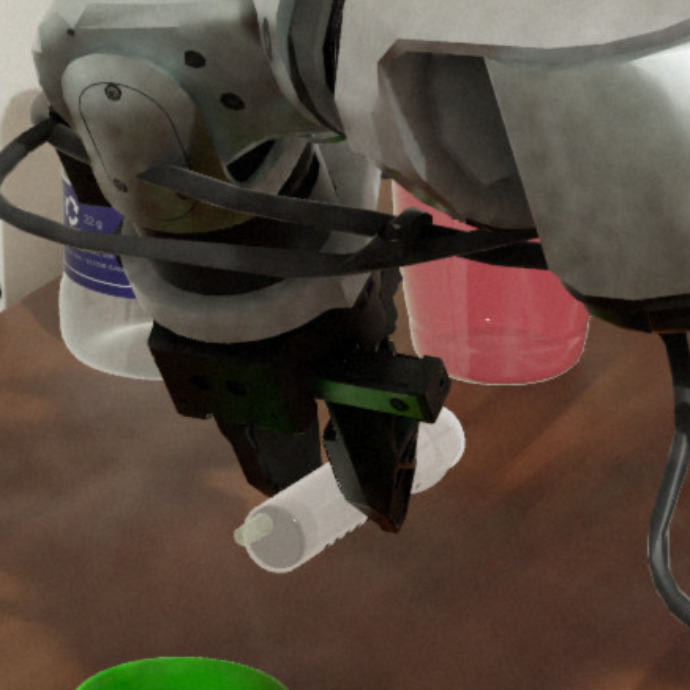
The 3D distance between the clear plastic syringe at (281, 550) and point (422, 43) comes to 0.264 m.
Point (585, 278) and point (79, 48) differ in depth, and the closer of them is point (585, 278).
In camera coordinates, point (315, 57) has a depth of 0.818 m.
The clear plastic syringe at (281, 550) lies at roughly 0.996 m from the camera.
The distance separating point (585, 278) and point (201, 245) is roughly 0.148 m.
